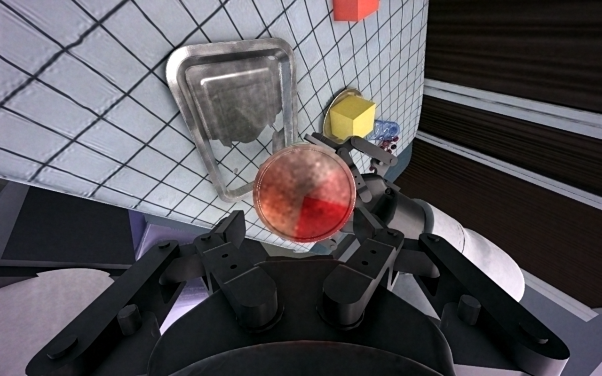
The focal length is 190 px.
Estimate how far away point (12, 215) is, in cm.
28.4
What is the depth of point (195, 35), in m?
0.219
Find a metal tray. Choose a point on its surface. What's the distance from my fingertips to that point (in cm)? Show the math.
Where the fingertips would meet: at (299, 217), depth ≈ 15.3 cm
Metal tray: at (221, 73), depth ≈ 25.5 cm
Ahead = object depth - fingertip depth = 25.5 - 15.3 = 10.2 cm
Right of the fingertips ≈ -10.7 cm
Down from the fingertips ≈ -18.0 cm
Distance = √(ahead² + right² + down²) = √(10.2² + (-10.7)² + (-18.0)²) = 23.3 cm
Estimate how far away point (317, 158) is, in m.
0.118
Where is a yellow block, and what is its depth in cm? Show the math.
Pixel: (361, 119)
Edges: (330, 118), (374, 114)
Span in the image = √((374 - 330)² + (118 - 114)²) = 44 px
Actual span ≈ 9.6 cm
Distance = focal length · actual span / span in the image = 190 · 9.6 / 44 = 41.5 cm
